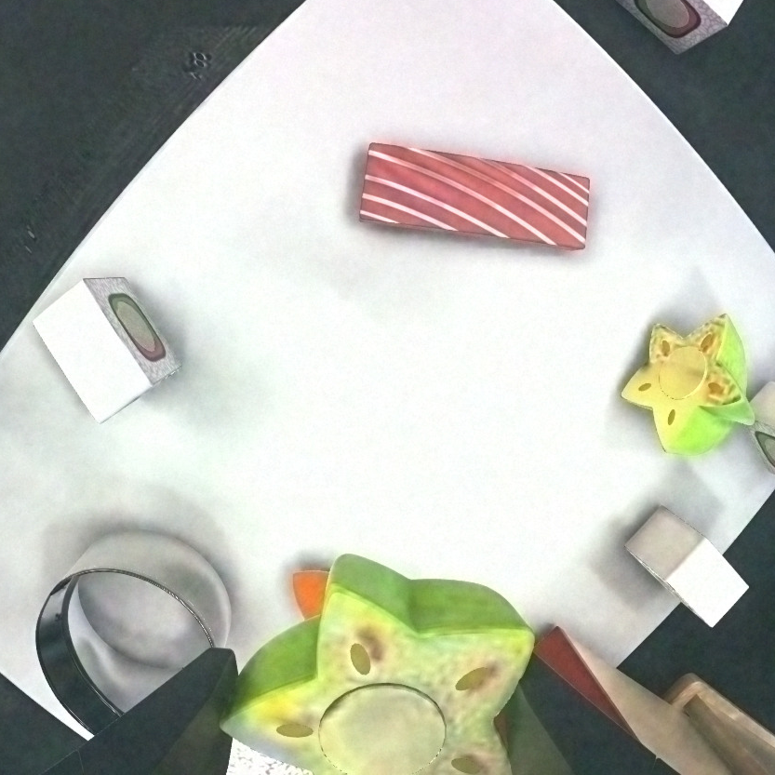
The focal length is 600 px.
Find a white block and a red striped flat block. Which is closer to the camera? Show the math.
White block: pixel (107, 369), depth ≈ 15.5 cm
Red striped flat block: pixel (542, 195), depth ≈ 18.8 cm
Depths: 15.5 < 18.8
Answer: white block
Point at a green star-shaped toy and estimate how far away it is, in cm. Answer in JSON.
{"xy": [354, 681], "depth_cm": 7.6}
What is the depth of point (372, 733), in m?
0.075
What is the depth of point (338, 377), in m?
0.199
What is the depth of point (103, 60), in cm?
18.8
